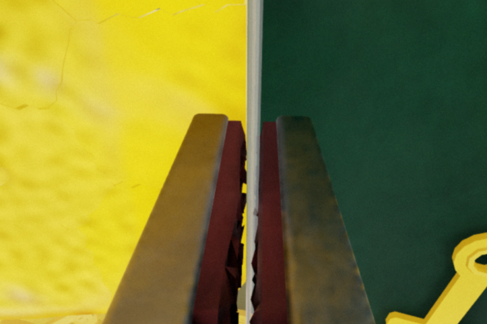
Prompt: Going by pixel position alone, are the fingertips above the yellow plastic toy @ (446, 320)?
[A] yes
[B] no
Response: A

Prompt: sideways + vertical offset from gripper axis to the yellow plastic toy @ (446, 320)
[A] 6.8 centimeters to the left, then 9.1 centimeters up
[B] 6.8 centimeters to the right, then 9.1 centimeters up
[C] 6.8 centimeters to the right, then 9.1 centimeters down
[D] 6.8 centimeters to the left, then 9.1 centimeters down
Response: C

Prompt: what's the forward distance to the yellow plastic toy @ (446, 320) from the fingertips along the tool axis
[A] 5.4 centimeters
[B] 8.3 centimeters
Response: A

